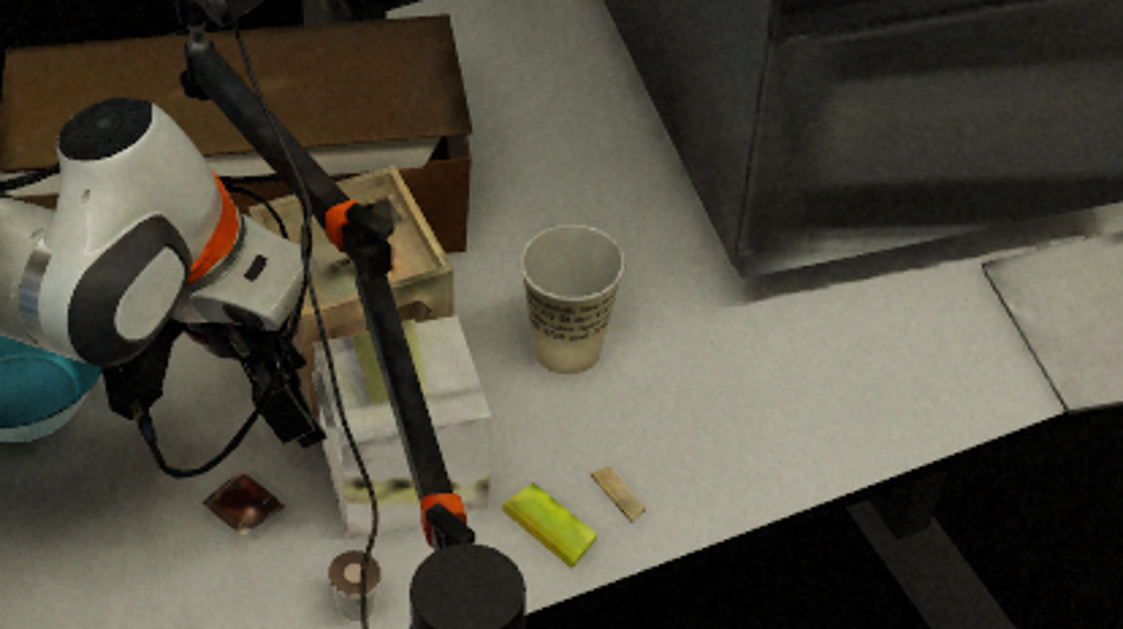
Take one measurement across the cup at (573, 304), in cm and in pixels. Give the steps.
Physical size: about 13.5 cm
Edge pixels: (573, 225), (573, 374)
Size in pixels = 374 - 225 = 149 px
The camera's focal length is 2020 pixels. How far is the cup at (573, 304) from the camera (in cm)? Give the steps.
Distance = focal length * physical size / size in pixels = 2020 * 13.5 / 149 = 183.0 cm
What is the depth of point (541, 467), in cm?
176.9
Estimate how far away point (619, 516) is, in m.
1.74
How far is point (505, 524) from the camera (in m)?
1.73
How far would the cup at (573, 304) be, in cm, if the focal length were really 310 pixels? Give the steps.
Distance = focal length * physical size / size in pixels = 310 * 13.5 / 149 = 28.1 cm
